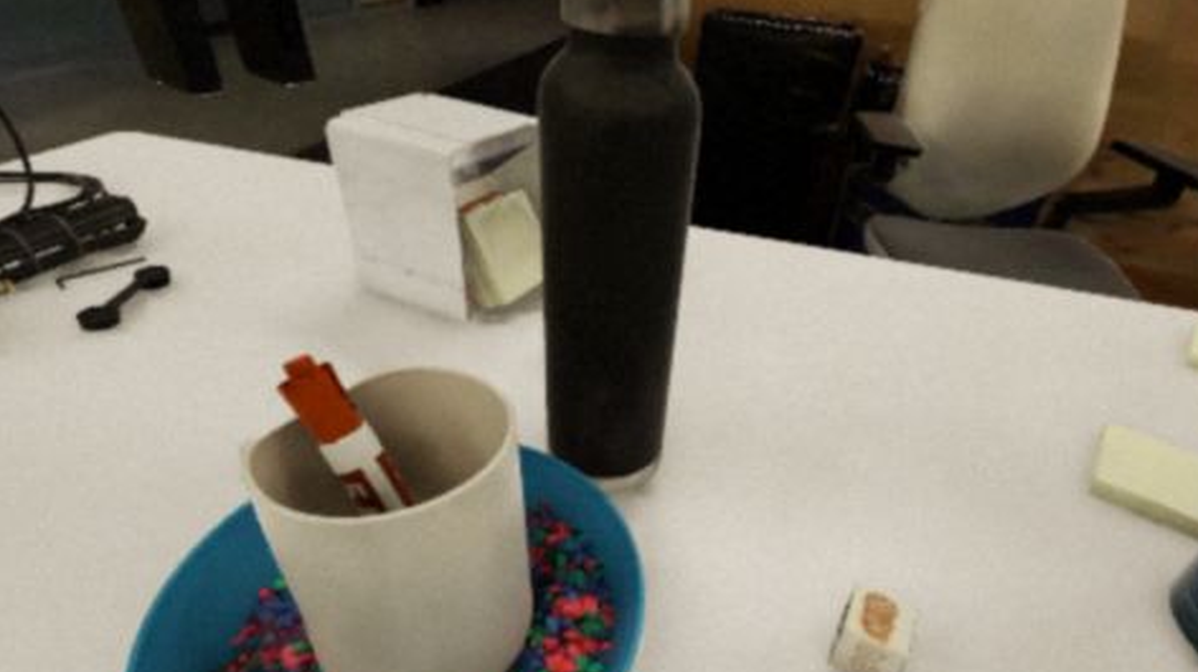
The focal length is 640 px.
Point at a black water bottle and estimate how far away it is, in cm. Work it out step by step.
Position in the image: (605, 353)
Endpoints: (619, 35), (619, 491)
Apparent span = 491 - 35 = 456 px
Actual span: about 23.5 cm
Depth = focal length * actual span / apparent span = 640 * 23.5 / 456 = 33.0 cm
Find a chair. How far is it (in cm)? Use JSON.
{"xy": [996, 120], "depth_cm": 139.9}
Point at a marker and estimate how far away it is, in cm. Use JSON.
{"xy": [374, 485], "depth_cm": 21.6}
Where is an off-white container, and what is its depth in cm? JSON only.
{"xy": [366, 581], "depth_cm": 18.0}
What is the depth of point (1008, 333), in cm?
58.6
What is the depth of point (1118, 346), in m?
0.586
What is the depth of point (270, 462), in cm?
20.2
